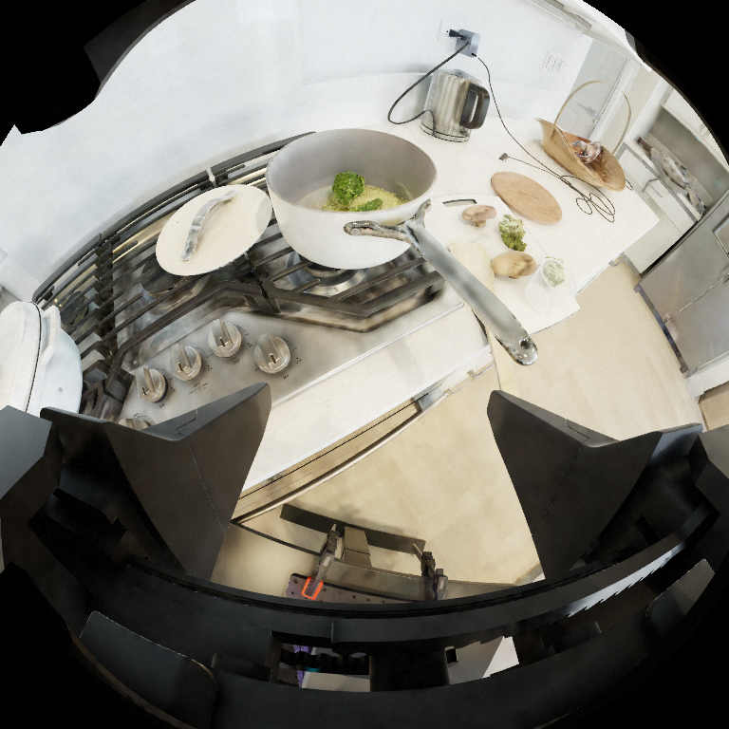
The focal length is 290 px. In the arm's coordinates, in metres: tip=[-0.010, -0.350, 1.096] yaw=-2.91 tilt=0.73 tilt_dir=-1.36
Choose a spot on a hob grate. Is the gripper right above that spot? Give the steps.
Hob grate: pixel (270, 306)
Going straight down, the gripper lands at: (354, 458)
Error right in the picture ≈ -0.128 m
Error up in the picture ≈ 0.168 m
Picture right, in the arm's axes = (cos(yaw), sin(yaw)) = (cos(-2.91), sin(-2.91)) = (-0.973, -0.230)
Picture up, in the arm's axes = (-sin(yaw), cos(yaw)) = (0.230, -0.973)
Move = error right × picture right + error up × picture up = -0.128 × (-0.973, -0.230) + 0.168 × (0.230, -0.973) = (0.163, -0.134) m
Target = tip + move = (-0.010, -0.350) + (0.163, -0.134) = (0.153, -0.484) m
Distance to move = √(0.163² + (-0.134)²) = 0.211 m
Lined up (within 0.02 m)? 0.211 ≥ 0.02, so no
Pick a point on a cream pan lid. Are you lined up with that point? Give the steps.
Cream pan lid: pixel (232, 222)
Going straight down, the gripper lands at: (354, 458)
Error right in the picture ≈ -0.207 m
Error up in the picture ≈ 0.294 m
Picture right, in the arm's axes = (cos(yaw), sin(yaw)) = (cos(-2.91), sin(-2.91)) = (-0.973, -0.230)
Picture up, in the arm's axes = (-sin(yaw), cos(yaw)) = (0.230, -0.973)
Move = error right × picture right + error up × picture up = -0.207 × (-0.973, -0.230) + 0.294 × (0.230, -0.973) = (0.269, -0.238) m
Target = tip + move = (-0.010, -0.350) + (0.269, -0.238) = (0.259, -0.588) m
Distance to move = √(0.269² + (-0.238)²) = 0.359 m
Lined up (within 0.02 m)? 0.359 ≥ 0.02, so no
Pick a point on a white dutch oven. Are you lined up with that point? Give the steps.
White dutch oven: pixel (63, 366)
Going straight down, the gripper lands at: (354, 458)
Error right in the picture ≈ -0.401 m
Error up in the picture ≈ 0.040 m
Picture right, in the arm's axes = (cos(yaw), sin(yaw)) = (cos(-2.91), sin(-2.91)) = (-0.973, -0.230)
Picture up, in the arm's axes = (-sin(yaw), cos(yaw)) = (0.230, -0.973)
Move = error right × picture right + error up × picture up = -0.401 × (-0.973, -0.230) + 0.040 × (0.230, -0.973) = (0.399, 0.053) m
Target = tip + move = (-0.010, -0.350) + (0.399, 0.053) = (0.389, -0.297) m
Distance to move = √(0.399² + 0.053²) = 0.403 m
Lined up (within 0.02 m)? 0.403 ≥ 0.02, so no
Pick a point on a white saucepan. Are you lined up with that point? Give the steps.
White saucepan: pixel (374, 150)
Going straight down, the gripper lands at: (354, 458)
Error right in the picture ≈ 0.001 m
Error up in the picture ≈ 0.382 m
Picture right, in the arm's axes = (cos(yaw), sin(yaw)) = (cos(-2.91), sin(-2.91)) = (-0.973, -0.230)
Picture up, in the arm's axes = (-sin(yaw), cos(yaw)) = (0.230, -0.973)
Move = error right × picture right + error up × picture up = 0.001 × (-0.973, -0.230) + 0.382 × (0.230, -0.973) = (0.087, -0.372) m
Target = tip + move = (-0.010, -0.350) + (0.087, -0.372) = (0.077, -0.722) m
Distance to move = √(0.087² + (-0.372)²) = 0.382 m
Lined up (within 0.02 m)? 0.382 ≥ 0.02, so no
